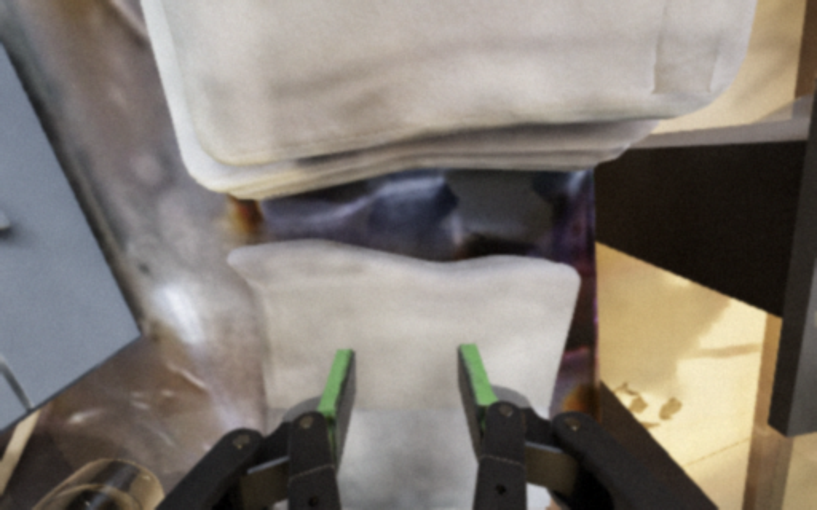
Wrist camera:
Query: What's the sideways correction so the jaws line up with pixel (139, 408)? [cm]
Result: 18.0 cm to the left.
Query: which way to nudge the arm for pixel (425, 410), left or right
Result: Right.
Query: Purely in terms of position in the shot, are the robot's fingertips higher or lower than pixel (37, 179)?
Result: Lower.
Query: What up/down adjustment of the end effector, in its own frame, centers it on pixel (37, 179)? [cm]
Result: 8.3 cm up.
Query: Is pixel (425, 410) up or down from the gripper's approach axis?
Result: Down.
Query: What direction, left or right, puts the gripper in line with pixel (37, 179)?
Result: Left.
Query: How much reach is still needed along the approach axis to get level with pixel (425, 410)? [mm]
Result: 23 mm.
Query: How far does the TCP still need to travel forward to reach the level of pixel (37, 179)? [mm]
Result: 30 mm.
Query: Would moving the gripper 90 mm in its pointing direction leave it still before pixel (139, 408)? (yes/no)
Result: No.
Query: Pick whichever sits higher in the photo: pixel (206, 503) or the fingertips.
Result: The fingertips.
